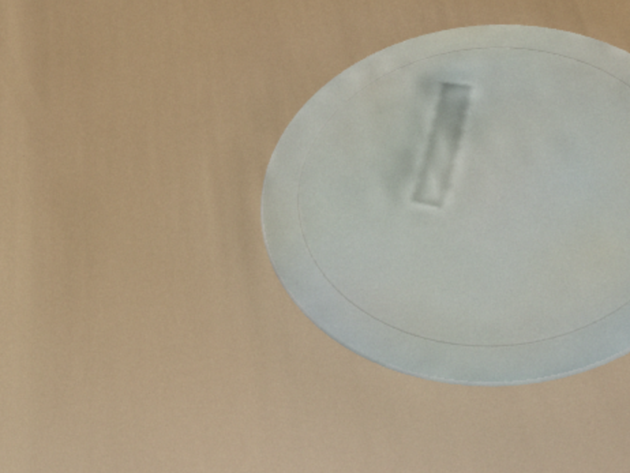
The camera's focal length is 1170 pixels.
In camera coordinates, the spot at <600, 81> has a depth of 0.20 meters.
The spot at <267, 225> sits 0.19 meters from the camera.
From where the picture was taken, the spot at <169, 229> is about 0.19 meters away.
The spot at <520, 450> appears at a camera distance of 0.16 meters.
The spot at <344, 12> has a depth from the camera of 0.22 meters.
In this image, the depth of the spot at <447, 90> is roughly 0.20 meters.
